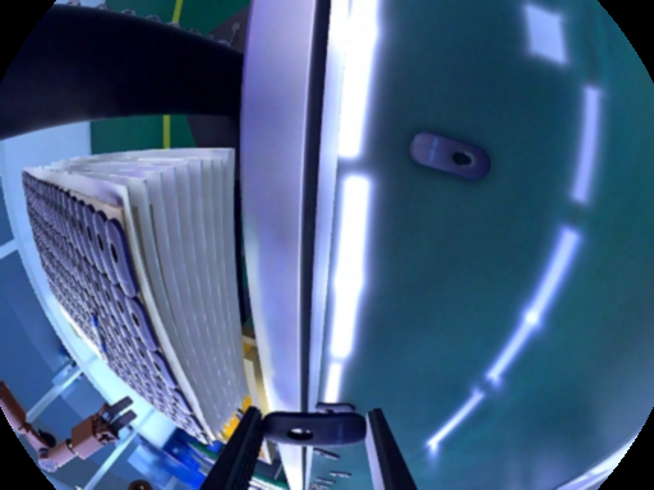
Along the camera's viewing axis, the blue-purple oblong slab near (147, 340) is 150 mm out.
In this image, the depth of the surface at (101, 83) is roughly 154 mm.
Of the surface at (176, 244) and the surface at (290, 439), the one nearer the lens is the surface at (290, 439).
